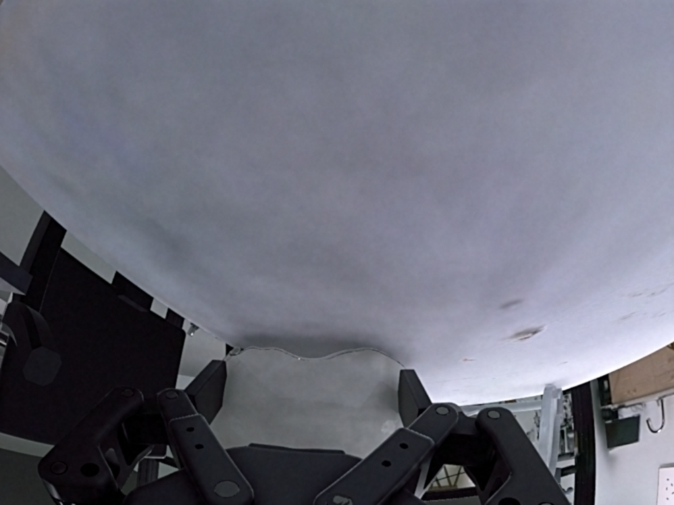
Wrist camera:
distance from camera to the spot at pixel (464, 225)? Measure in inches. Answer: approximately 2.5 inches
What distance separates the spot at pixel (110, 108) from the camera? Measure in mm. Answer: approximately 40 millimetres
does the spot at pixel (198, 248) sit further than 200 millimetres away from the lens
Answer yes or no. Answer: no
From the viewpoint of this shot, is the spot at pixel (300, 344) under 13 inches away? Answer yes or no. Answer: yes
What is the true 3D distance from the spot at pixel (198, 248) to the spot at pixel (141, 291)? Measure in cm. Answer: approximately 58.6 centimetres
